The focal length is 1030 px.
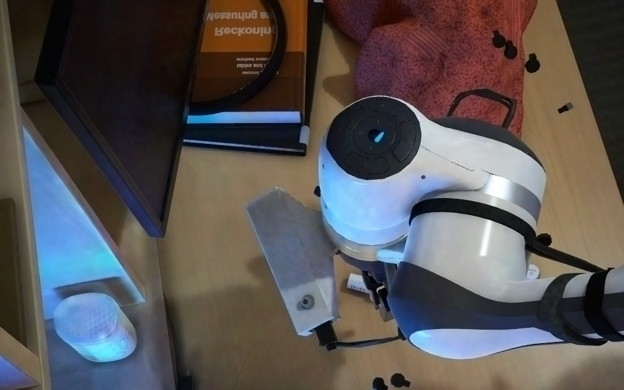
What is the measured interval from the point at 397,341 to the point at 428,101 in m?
0.270

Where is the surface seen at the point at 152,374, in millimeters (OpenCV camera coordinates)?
(-176, 198, 1135)

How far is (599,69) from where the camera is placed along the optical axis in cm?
210.8

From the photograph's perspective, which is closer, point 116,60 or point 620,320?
point 620,320

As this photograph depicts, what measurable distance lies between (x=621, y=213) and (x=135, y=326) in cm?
57.4

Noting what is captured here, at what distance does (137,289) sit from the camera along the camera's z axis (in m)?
1.122

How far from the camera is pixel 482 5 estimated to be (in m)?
1.116

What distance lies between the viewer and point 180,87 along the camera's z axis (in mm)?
1070

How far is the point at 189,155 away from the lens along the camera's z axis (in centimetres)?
124.4

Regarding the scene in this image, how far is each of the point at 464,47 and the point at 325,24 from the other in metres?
0.251

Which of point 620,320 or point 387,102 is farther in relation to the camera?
point 387,102

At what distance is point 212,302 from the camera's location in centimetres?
117.3

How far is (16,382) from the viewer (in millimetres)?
634

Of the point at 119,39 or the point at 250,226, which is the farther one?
the point at 250,226

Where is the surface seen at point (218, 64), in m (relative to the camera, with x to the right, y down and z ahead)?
(-0.111, -0.154, 1.216)

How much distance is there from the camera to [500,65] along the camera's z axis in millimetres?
1113

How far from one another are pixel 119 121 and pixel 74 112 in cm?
10.8

